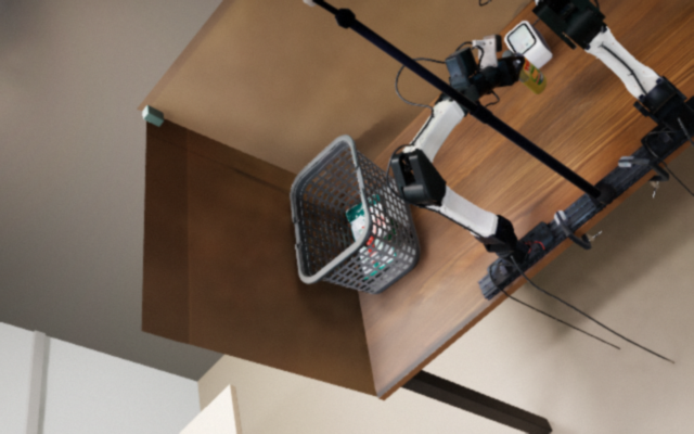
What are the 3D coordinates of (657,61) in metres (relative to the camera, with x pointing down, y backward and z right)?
(-0.389, -1.911, 0.776)

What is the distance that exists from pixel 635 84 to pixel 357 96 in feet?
3.299

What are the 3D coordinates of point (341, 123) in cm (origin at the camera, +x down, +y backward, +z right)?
(-31.0, -252.5, -2.0)

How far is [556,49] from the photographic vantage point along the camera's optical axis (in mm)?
2195

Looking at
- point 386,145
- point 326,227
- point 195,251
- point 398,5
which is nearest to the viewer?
point 195,251

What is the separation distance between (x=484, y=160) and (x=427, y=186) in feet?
1.932

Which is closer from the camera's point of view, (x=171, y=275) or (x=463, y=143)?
(x=171, y=275)

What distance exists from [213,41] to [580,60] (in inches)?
40.97

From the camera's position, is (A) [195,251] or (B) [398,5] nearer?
(A) [195,251]

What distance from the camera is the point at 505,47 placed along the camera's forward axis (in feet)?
7.763

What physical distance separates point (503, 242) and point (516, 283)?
0.540 ft

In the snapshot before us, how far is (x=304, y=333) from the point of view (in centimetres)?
216.9

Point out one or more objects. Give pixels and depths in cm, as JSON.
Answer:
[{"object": "grey plastic basket", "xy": [412, 254], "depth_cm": 222.9}]

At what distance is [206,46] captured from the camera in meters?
2.222

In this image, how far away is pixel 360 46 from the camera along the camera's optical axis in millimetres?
2340

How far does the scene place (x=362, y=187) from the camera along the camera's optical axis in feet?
7.116

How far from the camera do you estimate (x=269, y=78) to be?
234.5 centimetres

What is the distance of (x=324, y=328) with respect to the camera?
2.238 meters
